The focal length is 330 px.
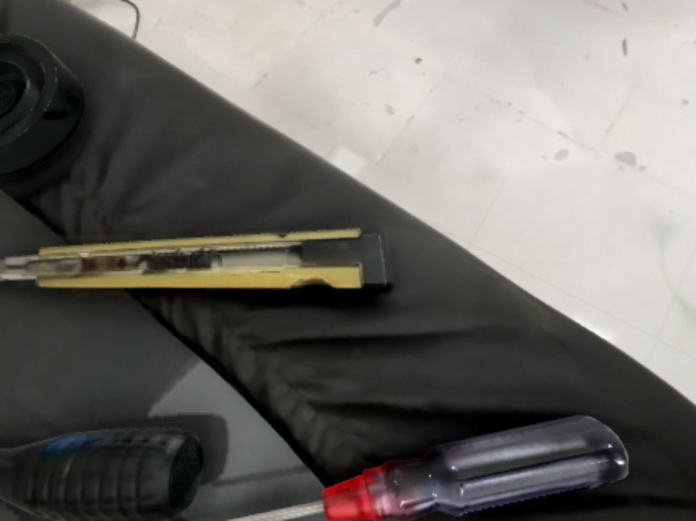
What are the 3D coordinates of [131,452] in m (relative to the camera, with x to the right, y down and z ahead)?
(-0.062, 0.054, 0.082)

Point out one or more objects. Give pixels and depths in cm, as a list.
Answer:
- black screwdriver (118, 465): 8.0 cm
- yellow utility knife (246, 255): 10.9 cm

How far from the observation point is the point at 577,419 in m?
0.094

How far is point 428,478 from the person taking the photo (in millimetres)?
83

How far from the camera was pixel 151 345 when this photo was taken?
0.364 feet

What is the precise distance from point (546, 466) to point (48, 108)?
0.196 m

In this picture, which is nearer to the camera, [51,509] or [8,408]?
[51,509]

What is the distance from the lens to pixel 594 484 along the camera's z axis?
8.5 centimetres

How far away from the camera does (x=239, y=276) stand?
0.104m

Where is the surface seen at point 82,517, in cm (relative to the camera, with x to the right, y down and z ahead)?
(-7.4, 7.1, 7.9)

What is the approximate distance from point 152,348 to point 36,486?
46 millimetres

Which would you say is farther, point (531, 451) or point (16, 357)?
point (16, 357)

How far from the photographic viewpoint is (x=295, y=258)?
0.352 ft

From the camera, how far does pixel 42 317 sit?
0.370 ft

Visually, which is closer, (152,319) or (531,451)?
(531,451)

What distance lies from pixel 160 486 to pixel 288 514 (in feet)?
0.114

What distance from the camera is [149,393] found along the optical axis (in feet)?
0.349
